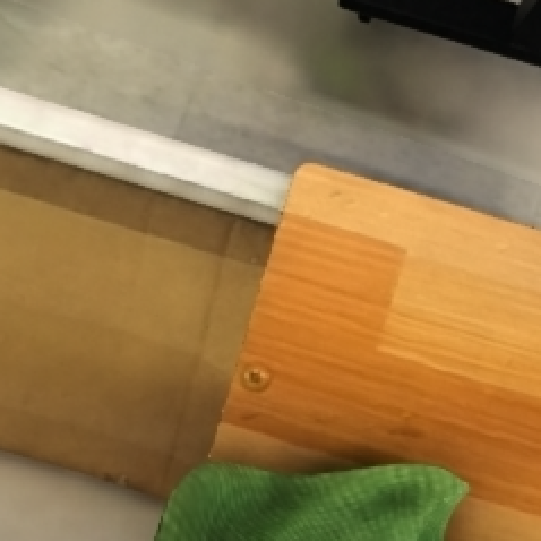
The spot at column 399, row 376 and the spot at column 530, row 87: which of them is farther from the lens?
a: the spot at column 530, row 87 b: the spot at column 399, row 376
a
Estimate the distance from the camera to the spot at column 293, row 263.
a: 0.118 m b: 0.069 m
a
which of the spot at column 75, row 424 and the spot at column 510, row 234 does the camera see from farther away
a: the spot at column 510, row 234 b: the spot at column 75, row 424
b
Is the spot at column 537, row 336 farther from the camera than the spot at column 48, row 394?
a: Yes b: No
b
